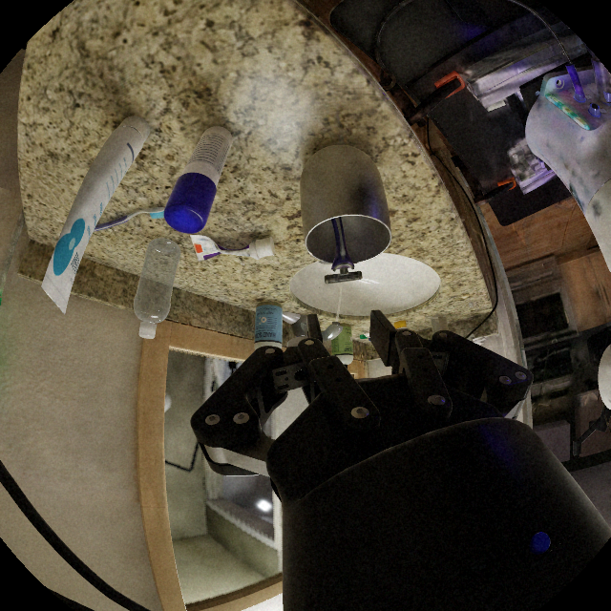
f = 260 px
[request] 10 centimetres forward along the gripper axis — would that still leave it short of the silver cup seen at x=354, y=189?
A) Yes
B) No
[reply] B
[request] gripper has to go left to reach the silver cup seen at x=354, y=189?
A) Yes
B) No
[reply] B
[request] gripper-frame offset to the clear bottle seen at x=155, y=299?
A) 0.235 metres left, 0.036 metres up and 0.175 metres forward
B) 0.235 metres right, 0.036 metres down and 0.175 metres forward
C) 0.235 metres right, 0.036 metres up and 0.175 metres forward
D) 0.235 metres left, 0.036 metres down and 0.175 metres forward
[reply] D
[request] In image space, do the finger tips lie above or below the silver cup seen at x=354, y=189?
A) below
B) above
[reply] A
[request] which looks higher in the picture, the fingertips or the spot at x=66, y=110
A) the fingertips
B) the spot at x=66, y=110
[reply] B
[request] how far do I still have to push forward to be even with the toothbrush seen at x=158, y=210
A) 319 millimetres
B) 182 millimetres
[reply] B
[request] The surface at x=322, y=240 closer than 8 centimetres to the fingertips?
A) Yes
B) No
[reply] B
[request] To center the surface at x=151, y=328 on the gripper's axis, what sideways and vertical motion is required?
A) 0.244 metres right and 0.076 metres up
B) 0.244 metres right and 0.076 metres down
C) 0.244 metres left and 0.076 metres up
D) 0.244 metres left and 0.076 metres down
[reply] D
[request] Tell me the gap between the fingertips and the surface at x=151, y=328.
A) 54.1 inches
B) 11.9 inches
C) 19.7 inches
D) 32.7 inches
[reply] B
